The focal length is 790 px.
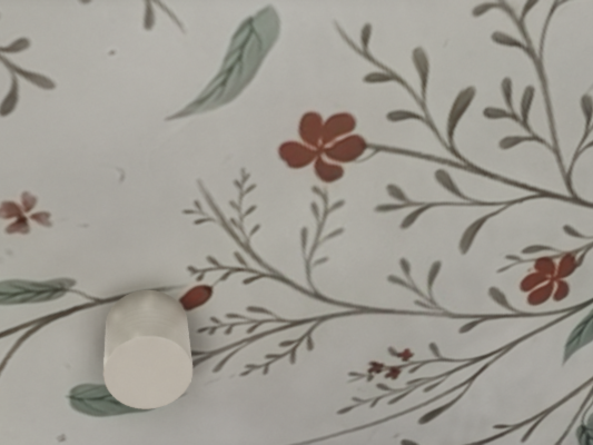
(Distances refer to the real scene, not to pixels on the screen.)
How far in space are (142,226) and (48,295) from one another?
1.11 inches

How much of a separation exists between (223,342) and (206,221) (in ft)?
0.11

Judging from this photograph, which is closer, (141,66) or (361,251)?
(141,66)

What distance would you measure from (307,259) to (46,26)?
0.08 metres

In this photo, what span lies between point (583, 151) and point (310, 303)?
77 mm

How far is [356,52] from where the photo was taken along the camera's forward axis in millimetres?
175

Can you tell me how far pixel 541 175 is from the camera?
0.20m

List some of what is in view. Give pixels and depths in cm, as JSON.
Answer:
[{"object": "white cylinder", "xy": [146, 330], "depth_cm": 17.4}]

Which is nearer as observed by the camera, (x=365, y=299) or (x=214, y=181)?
(x=214, y=181)

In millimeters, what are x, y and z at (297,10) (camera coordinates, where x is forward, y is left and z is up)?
(169, 0, 45)

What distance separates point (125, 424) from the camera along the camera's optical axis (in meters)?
0.20

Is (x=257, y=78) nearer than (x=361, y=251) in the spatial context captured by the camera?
Yes

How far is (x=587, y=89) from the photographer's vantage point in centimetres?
18.9

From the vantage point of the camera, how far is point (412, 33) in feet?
0.58

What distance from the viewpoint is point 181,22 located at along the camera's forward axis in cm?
16.5

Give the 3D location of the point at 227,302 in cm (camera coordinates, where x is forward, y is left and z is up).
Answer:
(19.5, 1.7, -2.0)

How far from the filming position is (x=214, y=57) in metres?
0.17

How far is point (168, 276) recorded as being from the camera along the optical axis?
0.621ft
